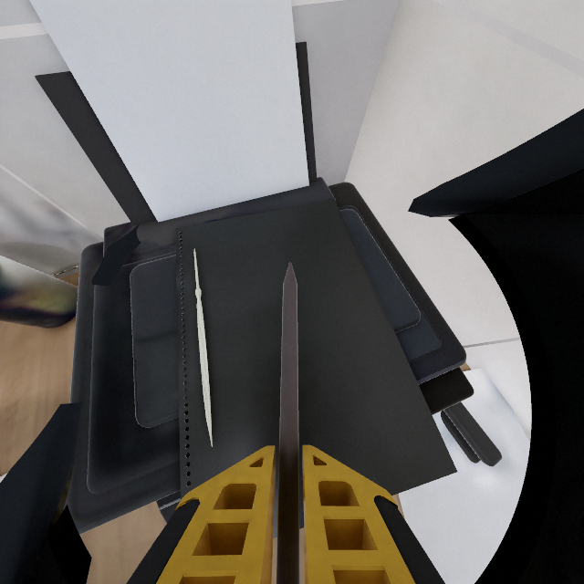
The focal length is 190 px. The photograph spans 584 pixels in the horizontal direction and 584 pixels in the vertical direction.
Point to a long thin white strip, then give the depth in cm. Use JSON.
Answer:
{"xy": [202, 351], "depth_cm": 17.9}

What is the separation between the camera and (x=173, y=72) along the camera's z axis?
185 millimetres

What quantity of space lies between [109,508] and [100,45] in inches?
14.95

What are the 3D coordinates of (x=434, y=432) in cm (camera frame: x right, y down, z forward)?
(12.0, 11.7, 16.0)

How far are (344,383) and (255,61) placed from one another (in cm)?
33.2

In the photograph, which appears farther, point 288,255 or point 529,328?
point 288,255

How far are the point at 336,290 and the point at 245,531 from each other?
0.181 meters

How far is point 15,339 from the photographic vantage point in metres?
0.322

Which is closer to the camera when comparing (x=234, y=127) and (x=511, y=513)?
(x=234, y=127)

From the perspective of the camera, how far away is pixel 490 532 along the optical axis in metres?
0.240

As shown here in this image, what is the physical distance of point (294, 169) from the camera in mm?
259

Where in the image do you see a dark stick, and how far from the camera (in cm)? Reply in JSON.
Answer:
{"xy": [292, 495], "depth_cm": 7.2}

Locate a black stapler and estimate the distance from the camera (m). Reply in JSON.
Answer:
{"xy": [460, 422], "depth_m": 0.257}

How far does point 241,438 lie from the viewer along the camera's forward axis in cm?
15.6

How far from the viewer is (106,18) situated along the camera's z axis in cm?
15.9

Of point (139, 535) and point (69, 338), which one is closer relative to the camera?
point (139, 535)

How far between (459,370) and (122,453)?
32.5cm

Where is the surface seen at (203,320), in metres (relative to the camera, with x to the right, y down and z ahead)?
(-0.089, 0.029, 0.193)

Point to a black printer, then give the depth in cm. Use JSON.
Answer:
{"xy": [140, 310], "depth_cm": 19.8}

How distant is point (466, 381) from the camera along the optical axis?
0.199m

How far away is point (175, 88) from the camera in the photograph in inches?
7.48
